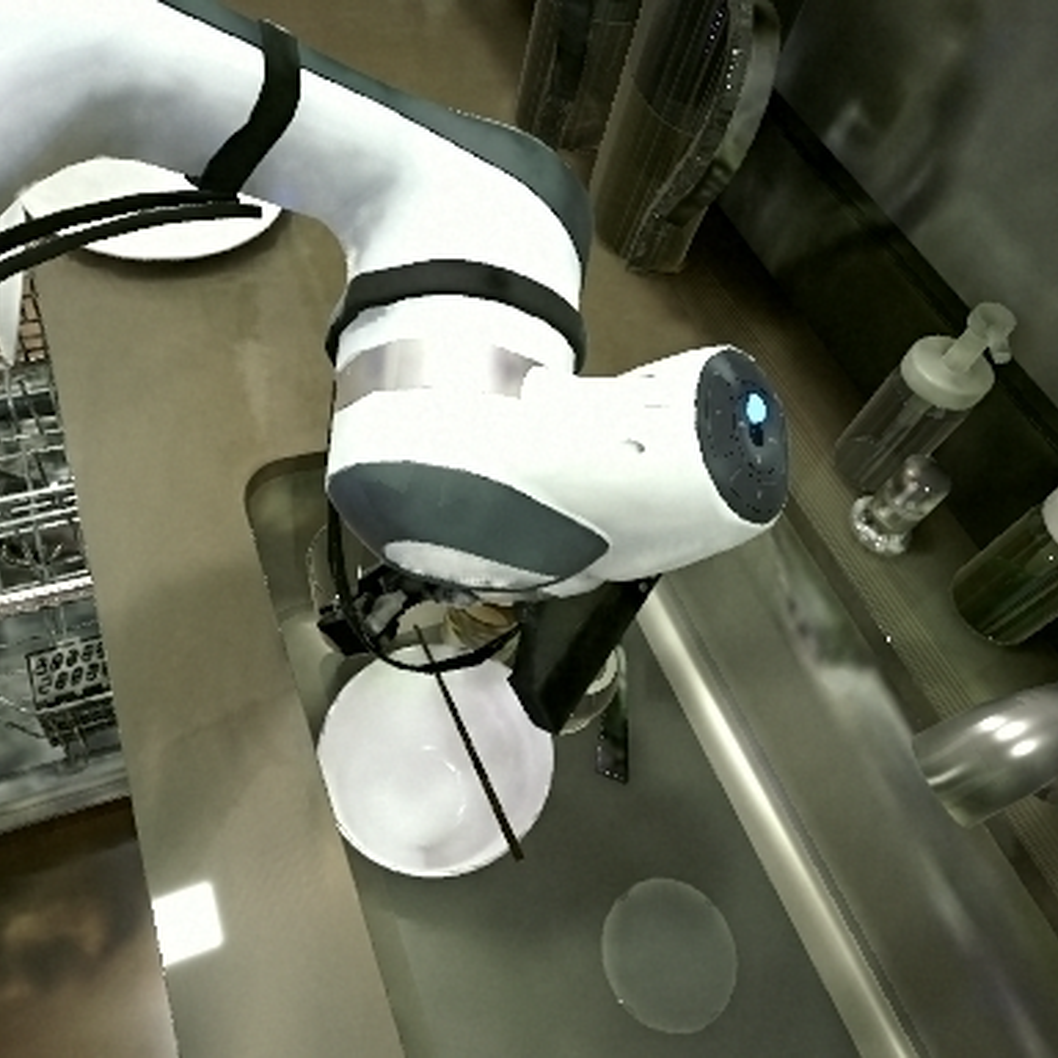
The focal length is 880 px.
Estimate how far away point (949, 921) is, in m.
0.62
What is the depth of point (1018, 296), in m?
0.63
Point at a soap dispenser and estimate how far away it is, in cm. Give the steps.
Position in the image: (880, 431)
Endpoints: (853, 484), (1002, 306)
Size in the image = sqrt((1002 - 853)**2 + (484 - 306)**2) = 232 px
Physical size ~ 16.2 cm
Depth = focal length * physical size / size in the image = 880 * 16.2 / 232 = 61.4 cm
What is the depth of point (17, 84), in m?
0.22
